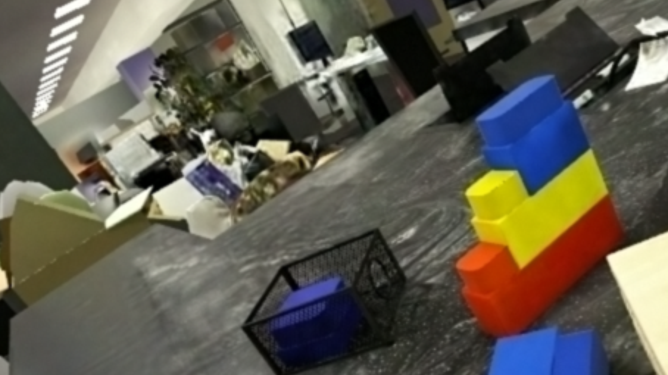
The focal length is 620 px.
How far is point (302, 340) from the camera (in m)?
0.51
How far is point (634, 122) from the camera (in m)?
0.63
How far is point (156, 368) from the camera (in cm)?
69.4
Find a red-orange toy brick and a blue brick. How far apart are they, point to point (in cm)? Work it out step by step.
Red-orange toy brick: at (539, 286), depth ≈ 42.4 cm
Blue brick: at (517, 137), depth ≈ 40.0 cm
Offset across the image ≈ 9.9 cm
Depth offset = 42.4 - 40.0 = 2.4 cm
Distance = sqrt(offset across the image^2 + depth offset^2) = sqrt(9.9^2 + 2.4^2) = 10.2 cm
